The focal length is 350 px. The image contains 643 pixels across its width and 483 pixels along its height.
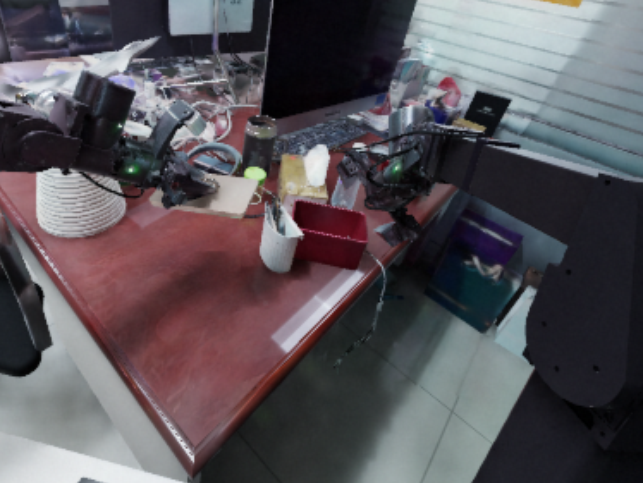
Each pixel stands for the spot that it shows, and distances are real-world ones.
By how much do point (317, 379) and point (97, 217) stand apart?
0.95 metres

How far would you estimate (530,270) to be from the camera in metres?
1.66

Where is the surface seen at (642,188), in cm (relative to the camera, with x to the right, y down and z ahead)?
(14.6, -2.9, 18.6)

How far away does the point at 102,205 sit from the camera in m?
0.61

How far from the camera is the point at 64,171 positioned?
34.9 centimetres

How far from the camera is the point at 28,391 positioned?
1.02m

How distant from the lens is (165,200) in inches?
17.00

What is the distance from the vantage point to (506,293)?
151.9cm

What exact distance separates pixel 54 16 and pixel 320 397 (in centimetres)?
206.1

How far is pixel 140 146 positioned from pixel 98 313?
0.30 meters

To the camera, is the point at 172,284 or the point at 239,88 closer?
the point at 172,284

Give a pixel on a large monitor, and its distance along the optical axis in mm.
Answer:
(313, 6), 770 mm

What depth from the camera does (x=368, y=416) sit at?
128.0cm

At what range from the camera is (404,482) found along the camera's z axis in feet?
3.87

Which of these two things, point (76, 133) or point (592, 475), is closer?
point (592, 475)

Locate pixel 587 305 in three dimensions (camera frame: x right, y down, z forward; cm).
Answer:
(13.0, 2.8, 20.6)

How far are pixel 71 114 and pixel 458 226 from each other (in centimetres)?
157.8

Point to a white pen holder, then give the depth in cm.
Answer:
[281, 253], 64.5 cm

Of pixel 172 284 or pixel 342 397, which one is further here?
pixel 342 397
